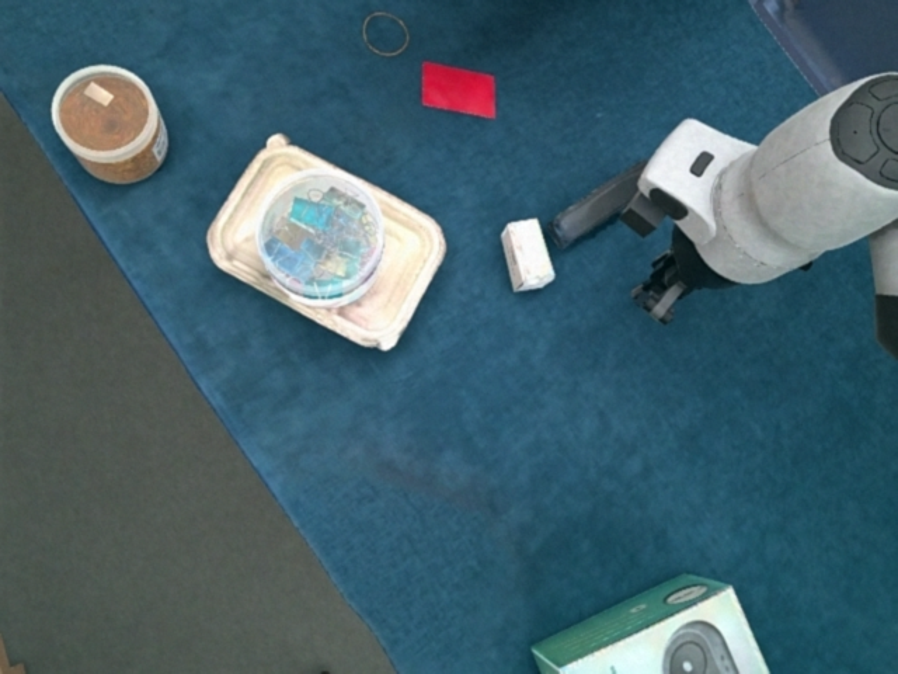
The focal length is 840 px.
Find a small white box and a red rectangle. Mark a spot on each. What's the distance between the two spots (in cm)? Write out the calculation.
Small white box: at (533, 268), depth ≈ 77.3 cm
Red rectangle: at (469, 89), depth ≈ 83.4 cm
Difference in the image plane ≈ 19.2 cm
Depth difference = 83.4 - 77.3 = 6.1 cm
Straight-line distance = sqrt(difference in the image plane^2 + depth difference^2) = sqrt(19.2^2 + 6.1^2) = 20.1 cm
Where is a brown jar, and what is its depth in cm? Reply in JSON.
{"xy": [143, 167], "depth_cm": 74.9}
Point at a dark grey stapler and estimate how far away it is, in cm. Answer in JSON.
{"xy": [580, 212], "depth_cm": 79.1}
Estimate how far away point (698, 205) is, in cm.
59.0
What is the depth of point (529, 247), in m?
0.777
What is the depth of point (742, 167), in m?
0.565
